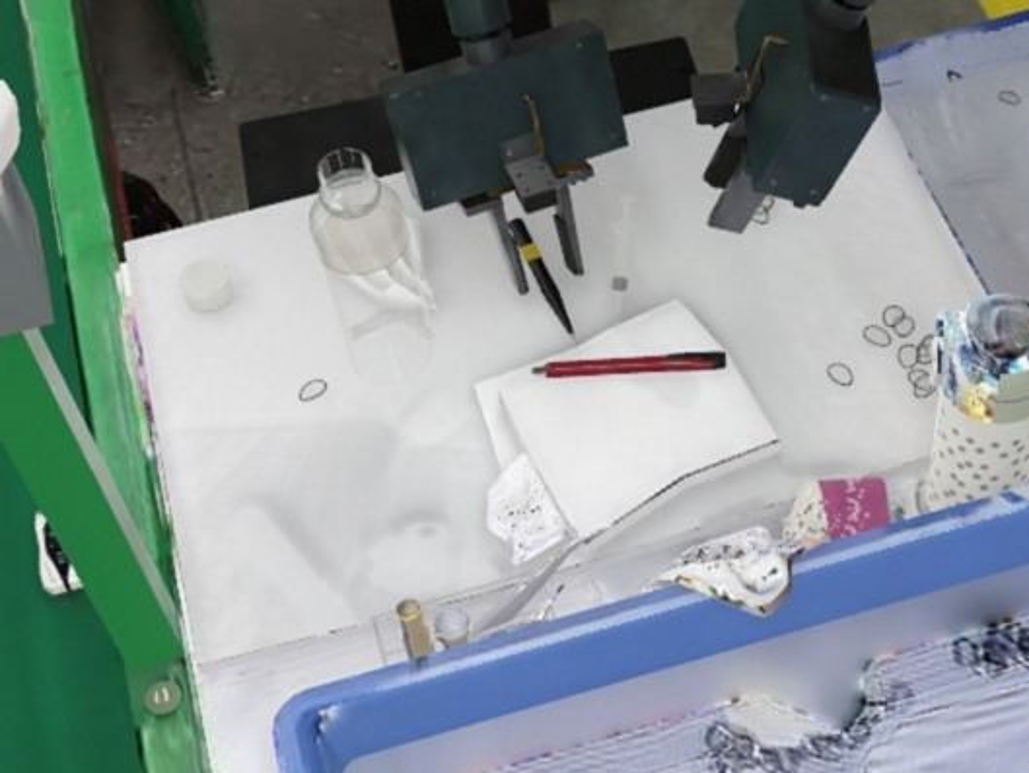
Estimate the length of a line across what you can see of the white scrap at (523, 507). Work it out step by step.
True size ≈ 4.5 cm
Endpoints: (488, 527), (548, 494)
Size in pixels = √((548 − 488)² + (527 − 494)²) = 68 px
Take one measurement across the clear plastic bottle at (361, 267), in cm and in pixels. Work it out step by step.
True size ≈ 6.2 cm
Endpoints: (323, 279), (413, 253)
Size in pixels = √((413 − 323)² + (279 − 253)²) = 94 px
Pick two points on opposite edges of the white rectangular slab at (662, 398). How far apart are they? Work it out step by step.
True size ≈ 15.4 cm
Endpoints: (535, 467), (733, 361)
Size in pixels = √((733 − 535)² + (467 − 361)²) = 225 px
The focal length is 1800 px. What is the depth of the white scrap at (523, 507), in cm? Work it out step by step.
Depth = focal length × true size / size in pixels = 1800 × 4.5 / 68 = 119.1 cm
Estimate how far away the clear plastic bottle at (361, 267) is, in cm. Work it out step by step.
Depth = focal length × true size / size in pixels = 1800 × 6.2 / 94 = 118.7 cm
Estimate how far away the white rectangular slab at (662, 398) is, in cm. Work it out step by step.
Depth = focal length × true size / size in pixels = 1800 × 15.4 / 225 = 123.2 cm
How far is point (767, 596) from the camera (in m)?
1.043
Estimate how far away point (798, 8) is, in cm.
103.5
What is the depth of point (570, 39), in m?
1.206
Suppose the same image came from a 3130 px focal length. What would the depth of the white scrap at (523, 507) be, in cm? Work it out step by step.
Depth = focal length × true size / size in pixels = 3130 × 4.5 / 68 = 207.1 cm
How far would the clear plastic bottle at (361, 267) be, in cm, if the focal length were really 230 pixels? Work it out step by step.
Depth = focal length × true size / size in pixels = 230 × 6.2 / 94 = 15.2 cm
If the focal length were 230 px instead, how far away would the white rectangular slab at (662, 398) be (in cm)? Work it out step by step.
Depth = focal length × true size / size in pixels = 230 × 15.4 / 225 = 15.7 cm
